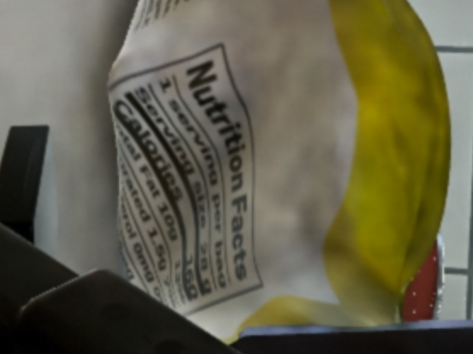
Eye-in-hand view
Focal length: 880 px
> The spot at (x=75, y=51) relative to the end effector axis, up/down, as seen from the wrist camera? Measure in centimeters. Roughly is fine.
up 1 centimetre
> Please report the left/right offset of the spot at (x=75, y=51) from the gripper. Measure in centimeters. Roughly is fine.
left 4 centimetres
